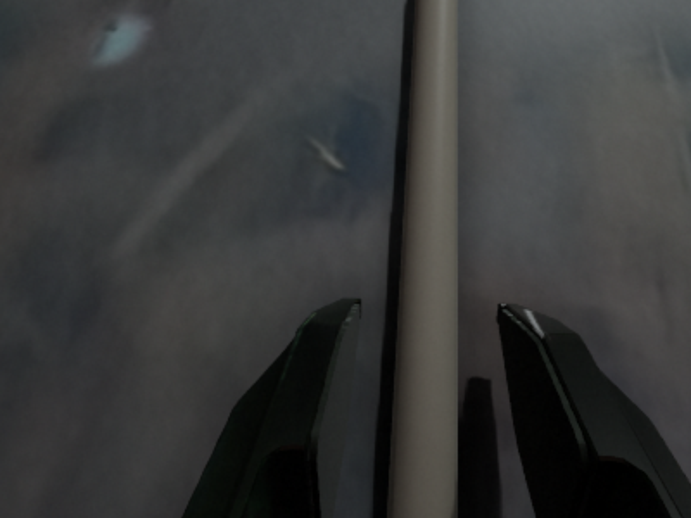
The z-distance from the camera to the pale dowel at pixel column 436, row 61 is 129 mm.
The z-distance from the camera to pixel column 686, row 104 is 129 mm.
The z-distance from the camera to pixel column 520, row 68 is 143 mm.
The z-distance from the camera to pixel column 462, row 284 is 120 mm.
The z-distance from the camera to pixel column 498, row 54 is 147 mm.
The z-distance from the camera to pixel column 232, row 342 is 124 mm.
